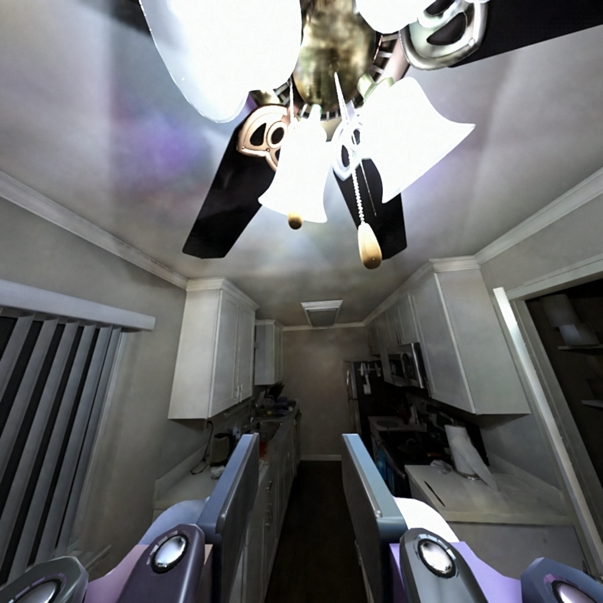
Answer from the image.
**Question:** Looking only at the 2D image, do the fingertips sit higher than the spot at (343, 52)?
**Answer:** no

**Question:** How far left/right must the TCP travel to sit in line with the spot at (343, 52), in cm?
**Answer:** 5 right

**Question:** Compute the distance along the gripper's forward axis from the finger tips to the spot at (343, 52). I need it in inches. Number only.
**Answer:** 4

